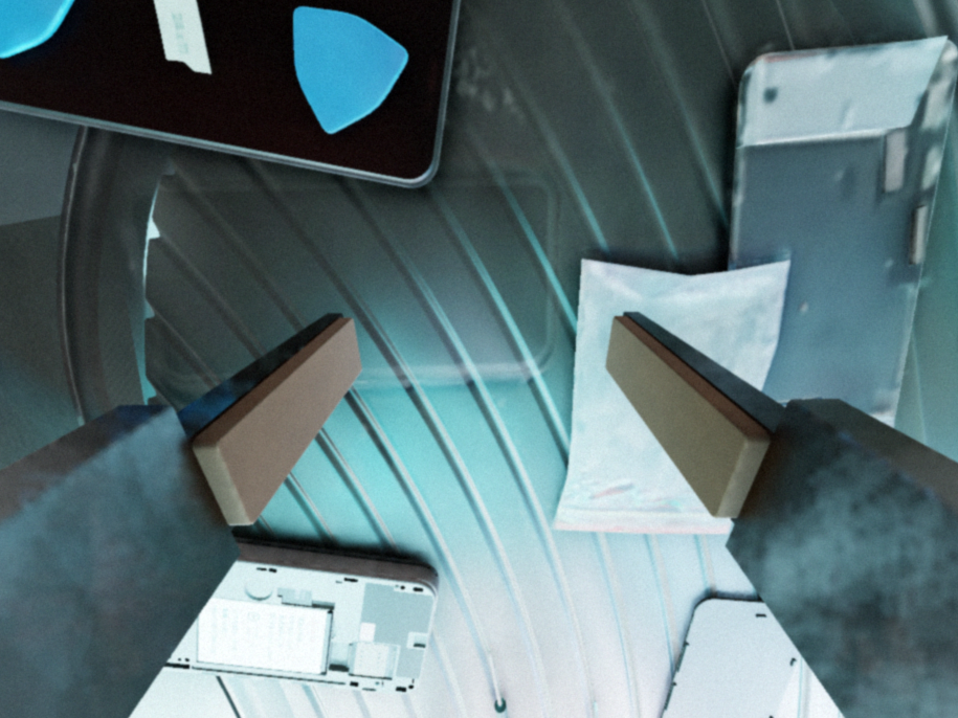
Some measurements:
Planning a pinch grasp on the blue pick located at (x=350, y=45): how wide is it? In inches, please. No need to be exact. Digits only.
1
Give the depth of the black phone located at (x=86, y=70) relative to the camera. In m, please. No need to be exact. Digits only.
0.09
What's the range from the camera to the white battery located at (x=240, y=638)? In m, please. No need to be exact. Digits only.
0.13
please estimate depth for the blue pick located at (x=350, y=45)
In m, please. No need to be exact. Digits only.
0.09
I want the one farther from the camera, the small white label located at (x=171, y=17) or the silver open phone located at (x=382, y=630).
silver open phone
